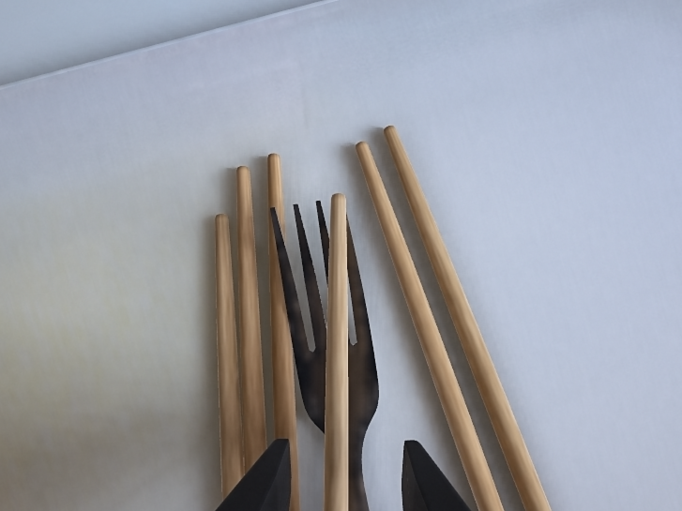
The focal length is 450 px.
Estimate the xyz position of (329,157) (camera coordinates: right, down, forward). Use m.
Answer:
(-0.003, -0.028, 0.130)

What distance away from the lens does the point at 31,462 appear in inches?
5.22

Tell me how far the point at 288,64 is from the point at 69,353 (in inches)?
4.14

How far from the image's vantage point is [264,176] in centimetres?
13.0

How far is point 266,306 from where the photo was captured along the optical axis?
131mm

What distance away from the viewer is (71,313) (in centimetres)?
13.2

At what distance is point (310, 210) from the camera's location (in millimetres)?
130

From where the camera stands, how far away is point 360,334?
12.7 centimetres

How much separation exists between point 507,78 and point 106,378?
0.477 feet

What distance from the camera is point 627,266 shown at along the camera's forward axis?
129 millimetres

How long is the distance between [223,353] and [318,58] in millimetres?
88

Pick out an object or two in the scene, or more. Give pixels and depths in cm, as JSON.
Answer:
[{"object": "chopstick", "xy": [337, 242], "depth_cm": 11.0}]

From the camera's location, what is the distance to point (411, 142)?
0.13 metres

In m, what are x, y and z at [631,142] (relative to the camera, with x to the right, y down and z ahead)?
(0.084, -0.032, 0.128)
